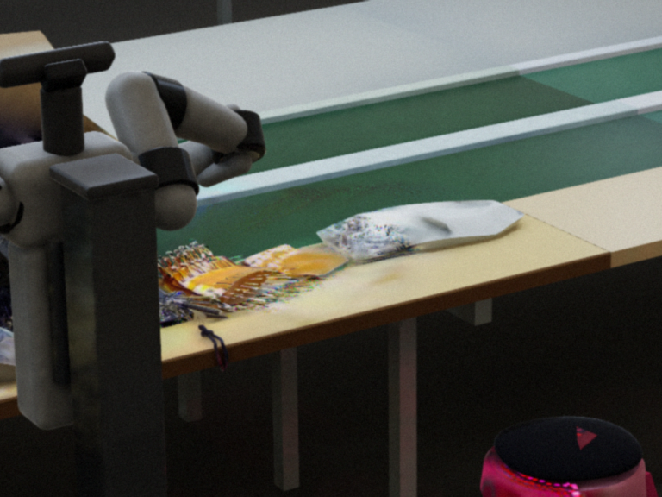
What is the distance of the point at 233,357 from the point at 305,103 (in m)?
1.52

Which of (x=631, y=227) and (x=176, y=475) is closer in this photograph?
(x=631, y=227)

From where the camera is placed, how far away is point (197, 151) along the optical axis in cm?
365.7

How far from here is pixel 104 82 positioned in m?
5.57

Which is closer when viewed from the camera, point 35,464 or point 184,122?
point 184,122

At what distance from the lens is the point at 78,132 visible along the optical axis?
3273 mm

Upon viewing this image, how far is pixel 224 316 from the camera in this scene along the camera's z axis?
4067 mm

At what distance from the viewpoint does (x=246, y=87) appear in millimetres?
5508

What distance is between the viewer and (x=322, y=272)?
4.25 m

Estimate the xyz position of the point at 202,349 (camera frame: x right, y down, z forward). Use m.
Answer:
(-0.218, 0.171, 3.925)

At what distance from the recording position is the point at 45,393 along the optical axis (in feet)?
10.97

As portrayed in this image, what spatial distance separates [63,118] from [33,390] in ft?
1.33

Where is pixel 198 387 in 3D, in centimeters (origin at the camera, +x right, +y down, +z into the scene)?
(-31.0, 32.6, 538.5)

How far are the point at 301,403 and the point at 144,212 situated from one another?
2355 mm

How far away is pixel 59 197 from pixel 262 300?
2.829 feet

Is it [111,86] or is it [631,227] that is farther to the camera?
[631,227]

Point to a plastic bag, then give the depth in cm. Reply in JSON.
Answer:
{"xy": [448, 217], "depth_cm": 441.7}

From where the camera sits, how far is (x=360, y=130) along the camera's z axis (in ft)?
17.05
